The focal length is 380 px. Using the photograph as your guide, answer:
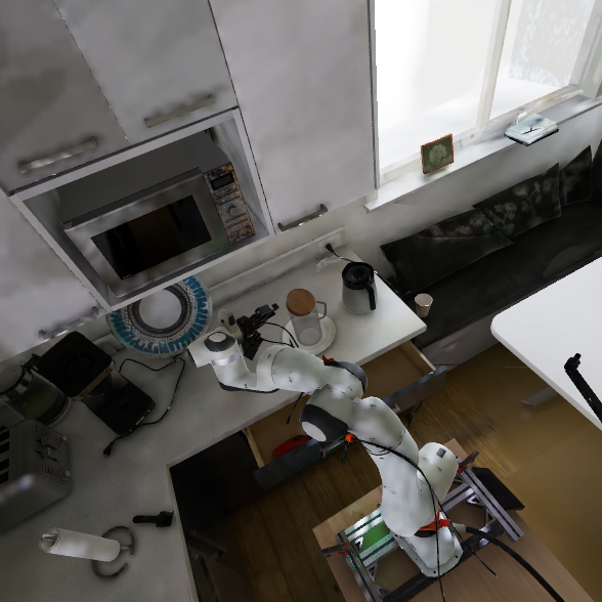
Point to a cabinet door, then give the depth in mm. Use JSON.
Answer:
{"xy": [165, 23], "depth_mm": 803}

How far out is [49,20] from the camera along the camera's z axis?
72.5cm

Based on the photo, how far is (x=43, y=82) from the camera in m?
0.776

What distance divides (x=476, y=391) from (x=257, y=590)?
157.4 centimetres

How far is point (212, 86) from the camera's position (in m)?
0.917

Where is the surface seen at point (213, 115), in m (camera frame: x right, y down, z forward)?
(-0.223, -0.473, 0.968)

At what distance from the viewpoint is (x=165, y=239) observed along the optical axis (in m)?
1.114

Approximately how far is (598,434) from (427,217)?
1.443m

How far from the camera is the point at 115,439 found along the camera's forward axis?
1.421m

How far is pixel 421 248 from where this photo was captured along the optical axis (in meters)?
2.086

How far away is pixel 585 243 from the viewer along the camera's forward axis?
223.1cm

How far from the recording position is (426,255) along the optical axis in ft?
6.892

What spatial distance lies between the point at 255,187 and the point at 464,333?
60.56 inches

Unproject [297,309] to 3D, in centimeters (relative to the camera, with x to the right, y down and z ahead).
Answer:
(-1.4, 3.2, 140.6)

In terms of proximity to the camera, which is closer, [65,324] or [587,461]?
[65,324]

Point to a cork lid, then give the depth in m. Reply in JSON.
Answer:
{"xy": [303, 300], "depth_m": 1.432}

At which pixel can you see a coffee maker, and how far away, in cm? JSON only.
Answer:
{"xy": [75, 359], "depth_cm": 128.2}

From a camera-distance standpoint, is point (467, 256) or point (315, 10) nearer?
point (315, 10)

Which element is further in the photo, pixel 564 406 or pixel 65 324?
pixel 564 406

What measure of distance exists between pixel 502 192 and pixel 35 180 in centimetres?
228.3
